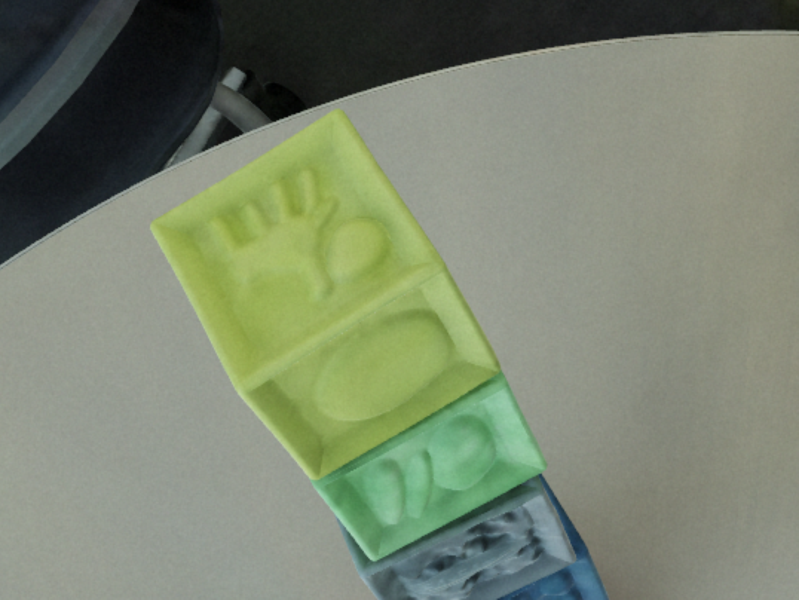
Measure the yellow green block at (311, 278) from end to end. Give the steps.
True span ≈ 7.4 cm
Edge pixels: (243, 167), (403, 429)
Apparent span = √((403 − 243)² + (429 − 167)²) = 307 px
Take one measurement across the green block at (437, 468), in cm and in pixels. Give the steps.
True span ≈ 5.3 cm
Edge pixels: (342, 522), (525, 419)
Apparent span = √((525 − 342)² + (522 − 419)²) = 210 px
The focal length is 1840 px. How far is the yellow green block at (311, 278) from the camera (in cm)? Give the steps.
Depth = focal length × true span / apparent span = 1840 × 7.4 / 307 = 44.4 cm
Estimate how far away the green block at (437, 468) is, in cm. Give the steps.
Depth = focal length × true span / apparent span = 1840 × 5.3 / 210 = 46.4 cm
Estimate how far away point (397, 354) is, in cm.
42.2
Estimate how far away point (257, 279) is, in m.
0.417
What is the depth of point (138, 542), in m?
0.697
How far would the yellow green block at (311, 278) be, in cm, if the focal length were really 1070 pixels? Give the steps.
Depth = focal length × true span / apparent span = 1070 × 7.4 / 307 = 25.8 cm
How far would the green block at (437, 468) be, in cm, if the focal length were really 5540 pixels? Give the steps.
Depth = focal length × true span / apparent span = 5540 × 5.3 / 210 = 139.8 cm
